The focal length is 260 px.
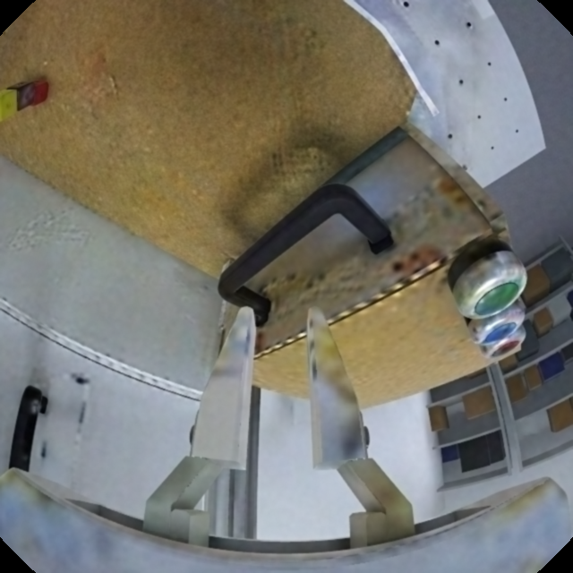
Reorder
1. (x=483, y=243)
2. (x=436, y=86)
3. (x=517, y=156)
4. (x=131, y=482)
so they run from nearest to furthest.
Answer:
(x=483, y=243) → (x=131, y=482) → (x=436, y=86) → (x=517, y=156)

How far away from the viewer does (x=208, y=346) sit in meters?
0.444

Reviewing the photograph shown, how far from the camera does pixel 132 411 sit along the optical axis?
313 millimetres

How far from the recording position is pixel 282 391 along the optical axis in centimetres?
45.9

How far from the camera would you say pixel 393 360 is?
13.72 inches

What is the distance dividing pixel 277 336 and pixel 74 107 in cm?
45.1

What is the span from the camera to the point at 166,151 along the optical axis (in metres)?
0.316

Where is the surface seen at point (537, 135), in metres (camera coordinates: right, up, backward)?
(0.664, 0.399, -0.378)

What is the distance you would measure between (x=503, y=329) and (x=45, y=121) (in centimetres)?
68.9

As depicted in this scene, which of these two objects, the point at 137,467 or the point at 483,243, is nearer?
the point at 483,243

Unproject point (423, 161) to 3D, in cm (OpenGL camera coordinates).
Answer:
(15.8, 14.4, -25.1)

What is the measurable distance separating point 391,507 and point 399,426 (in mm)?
1932

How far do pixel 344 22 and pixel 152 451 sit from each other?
0.618m

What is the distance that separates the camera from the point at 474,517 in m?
0.038

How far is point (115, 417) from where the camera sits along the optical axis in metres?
0.289

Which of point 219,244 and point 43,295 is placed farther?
point 219,244

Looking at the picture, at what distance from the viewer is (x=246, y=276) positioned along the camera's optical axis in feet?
0.957
